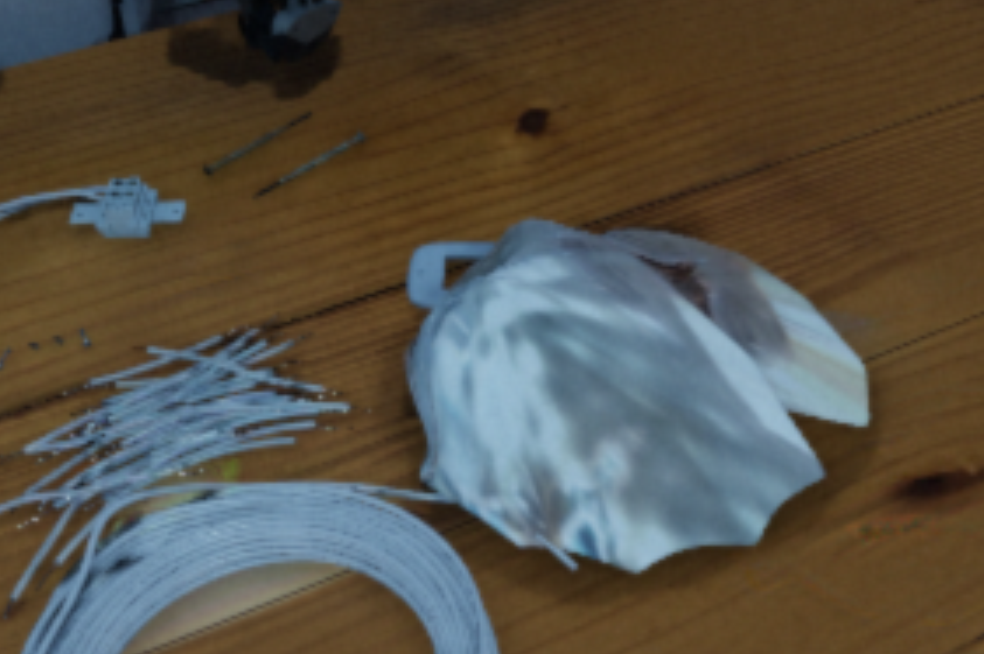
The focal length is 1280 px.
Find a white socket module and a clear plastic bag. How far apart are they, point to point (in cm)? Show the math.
White socket module: at (127, 211), depth ~ 90.5 cm
Clear plastic bag: at (642, 438), depth ~ 77.0 cm
Offset across the image ~ 39.4 cm
Depth offset = 90.5 - 77.0 = 13.5 cm
Distance = sqrt(offset across the image**2 + depth offset**2) = sqrt(39.4**2 + 13.5**2) = 41.6 cm
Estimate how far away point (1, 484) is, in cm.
77.2
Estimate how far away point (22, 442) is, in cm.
79.4
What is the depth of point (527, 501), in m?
0.755
